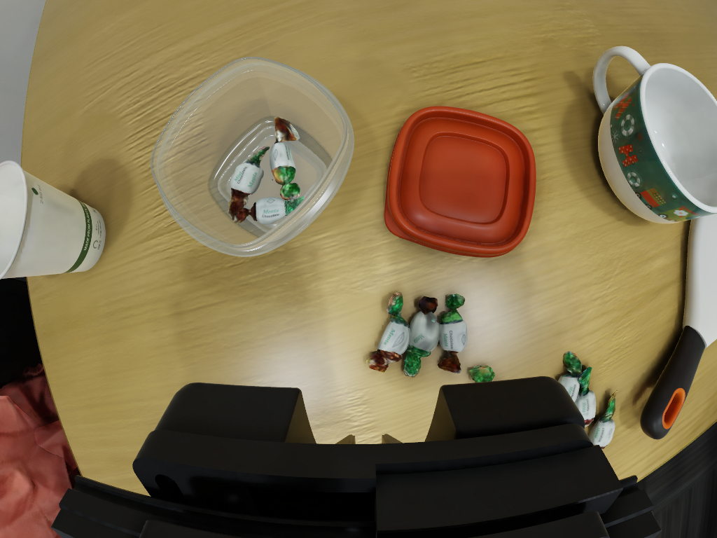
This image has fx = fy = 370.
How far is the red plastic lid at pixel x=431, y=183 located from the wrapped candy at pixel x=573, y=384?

189 mm

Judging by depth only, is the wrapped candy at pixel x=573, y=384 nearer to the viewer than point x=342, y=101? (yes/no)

Yes

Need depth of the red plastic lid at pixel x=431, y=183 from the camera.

261 mm

